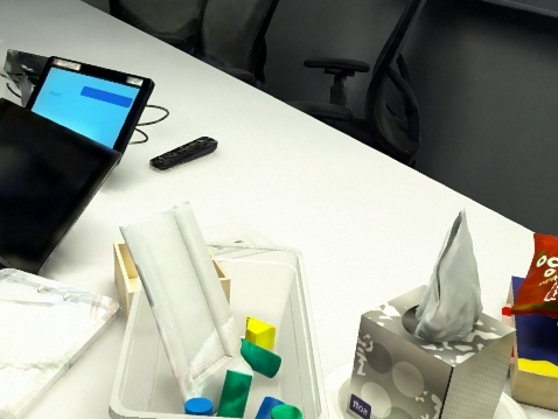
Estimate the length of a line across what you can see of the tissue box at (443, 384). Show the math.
Real span ≈ 16.6 cm
Endpoints: (357, 343), (495, 409)
Apparent span = √((495 - 357)² + (409 - 343)²) = 153 px
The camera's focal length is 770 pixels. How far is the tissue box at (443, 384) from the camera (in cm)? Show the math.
Depth = focal length · real span / apparent span = 770 · 16.6 / 153 = 83.5 cm
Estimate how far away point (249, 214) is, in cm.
134.6
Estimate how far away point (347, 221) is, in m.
1.336
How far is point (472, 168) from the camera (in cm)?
282.3
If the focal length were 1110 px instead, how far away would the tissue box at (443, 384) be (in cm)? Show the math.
Depth = focal length · real span / apparent span = 1110 · 16.6 / 153 = 120.4 cm
